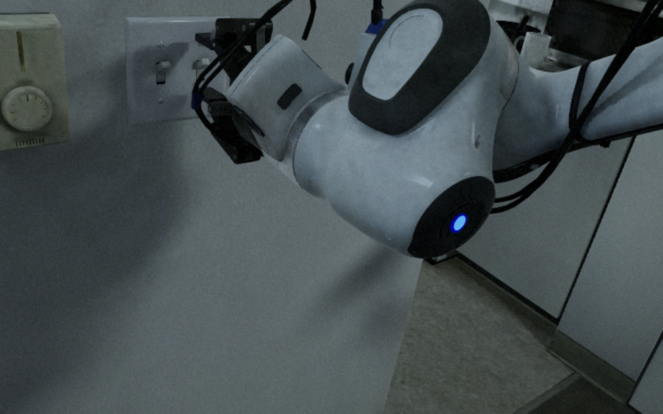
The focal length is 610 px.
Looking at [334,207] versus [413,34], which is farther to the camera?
[334,207]

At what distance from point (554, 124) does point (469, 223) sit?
0.123 m

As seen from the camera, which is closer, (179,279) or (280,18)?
(280,18)

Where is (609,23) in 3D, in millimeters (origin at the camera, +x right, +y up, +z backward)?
(967, 637, -2114)

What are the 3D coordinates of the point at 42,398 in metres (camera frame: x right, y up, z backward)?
(-0.352, -0.233, -0.741)

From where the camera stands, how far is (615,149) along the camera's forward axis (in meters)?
1.979

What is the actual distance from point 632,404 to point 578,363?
210 millimetres

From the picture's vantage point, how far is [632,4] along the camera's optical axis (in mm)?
2046

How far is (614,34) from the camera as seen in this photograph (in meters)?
2.111

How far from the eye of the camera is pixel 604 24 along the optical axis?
2128mm

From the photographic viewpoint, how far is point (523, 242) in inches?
91.65

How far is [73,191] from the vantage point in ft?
2.104

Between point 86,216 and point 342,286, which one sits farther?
point 342,286

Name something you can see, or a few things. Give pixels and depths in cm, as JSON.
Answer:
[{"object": "thermostat dial", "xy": [24, 113], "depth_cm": 52.7}, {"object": "mug", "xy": [532, 51], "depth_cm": 216.8}]

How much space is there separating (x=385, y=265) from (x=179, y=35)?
1.903 ft

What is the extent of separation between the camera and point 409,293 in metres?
1.167

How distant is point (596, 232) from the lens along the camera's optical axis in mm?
2109

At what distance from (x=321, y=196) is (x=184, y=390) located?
550mm
